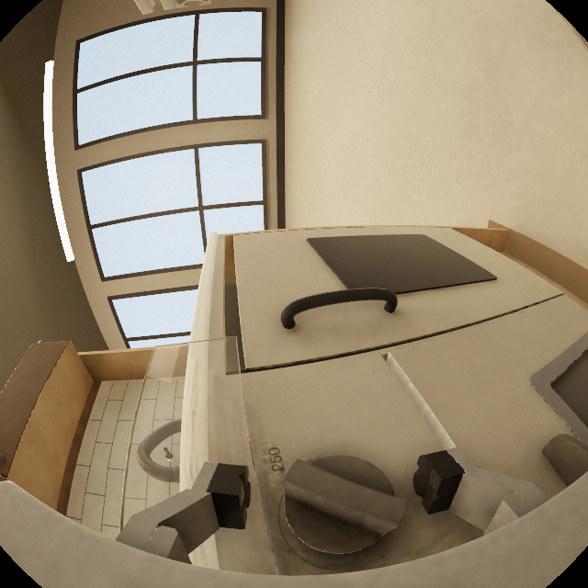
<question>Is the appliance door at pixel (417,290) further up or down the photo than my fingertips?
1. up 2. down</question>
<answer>1.</answer>
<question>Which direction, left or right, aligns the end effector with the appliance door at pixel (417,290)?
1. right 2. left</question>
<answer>1.</answer>
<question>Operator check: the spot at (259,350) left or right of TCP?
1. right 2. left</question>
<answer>2.</answer>
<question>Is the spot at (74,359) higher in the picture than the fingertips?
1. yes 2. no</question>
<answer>1.</answer>
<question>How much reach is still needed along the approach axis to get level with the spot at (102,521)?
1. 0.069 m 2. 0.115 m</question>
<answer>2.</answer>
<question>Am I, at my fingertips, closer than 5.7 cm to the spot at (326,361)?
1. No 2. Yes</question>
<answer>1.</answer>
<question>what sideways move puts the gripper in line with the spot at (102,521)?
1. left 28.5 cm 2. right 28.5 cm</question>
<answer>1.</answer>
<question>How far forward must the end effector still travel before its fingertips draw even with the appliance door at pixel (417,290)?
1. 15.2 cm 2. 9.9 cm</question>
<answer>1.</answer>
